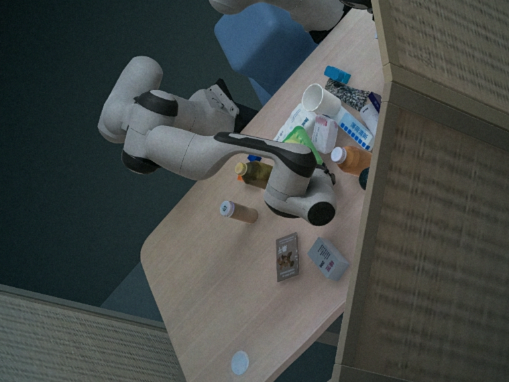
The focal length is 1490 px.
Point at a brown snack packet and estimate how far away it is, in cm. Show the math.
Pixel: (285, 260)
Edges: (287, 235), (288, 279)
Size in pixels = sqrt((288 - 287)^2 + (279 - 235)^2) = 44 px
Actual size ≈ 12.0 cm
Distance = focal length * actual size / size in pixels = 1490 * 12.0 / 44 = 406.4 cm
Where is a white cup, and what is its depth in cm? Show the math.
Pixel: (321, 102)
Edges: (304, 91), (336, 114)
Size in pixels = sqrt((336 - 304)^2 + (114 - 91)^2) = 39 px
Actual size ≈ 10.6 cm
Distance = focal length * actual size / size in pixels = 1490 * 10.6 / 39 = 405.0 cm
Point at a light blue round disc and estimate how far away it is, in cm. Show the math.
Pixel: (236, 361)
Edges: (240, 350), (240, 375)
Size in pixels = 375 - 350 = 25 px
Actual size ≈ 6.9 cm
Distance = focal length * actual size / size in pixels = 1490 * 6.9 / 25 = 411.2 cm
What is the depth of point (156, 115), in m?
3.760
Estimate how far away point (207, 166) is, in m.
3.678
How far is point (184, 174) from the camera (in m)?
3.707
